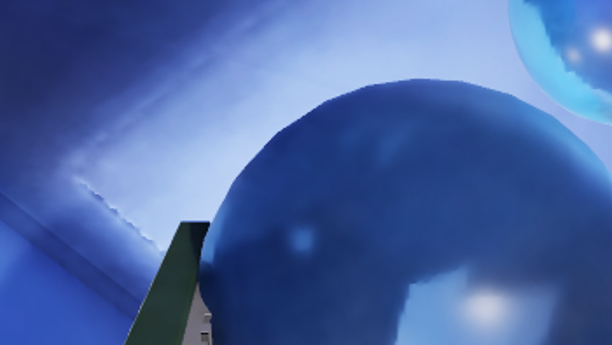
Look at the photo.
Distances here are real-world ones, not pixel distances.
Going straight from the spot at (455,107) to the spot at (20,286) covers 11 inches.
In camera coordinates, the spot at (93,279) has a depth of 16 inches.
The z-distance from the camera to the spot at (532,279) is 5 inches.
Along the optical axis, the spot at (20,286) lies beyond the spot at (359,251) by 10 inches.
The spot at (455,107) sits 5 inches from the camera.
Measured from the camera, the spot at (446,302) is 5 inches away.
